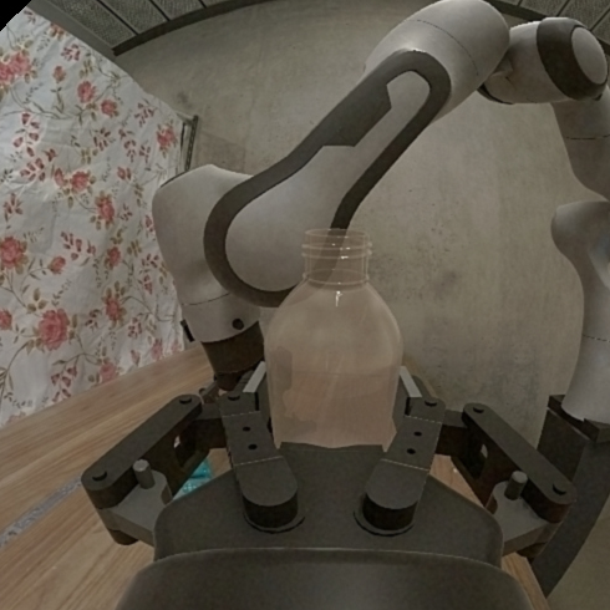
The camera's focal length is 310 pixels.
The distance between the camera and the point at [545, 267] comes out to 80.4 cm.
The distance between the camera and the point at [204, 384] comes out to 63.5 cm.
The distance between the camera and the clear dispenser bottle @ [335, 306] comes out to 10.7 cm.
The distance between the camera and the point at [585, 340] comes out to 36.5 cm.
The distance between the camera and the point at [227, 197] comes out to 19.9 cm.
The distance between the camera and the point at [52, 534] comes out to 15.8 cm.
In camera coordinates, the point at [156, 51] has a depth of 104.6 cm.
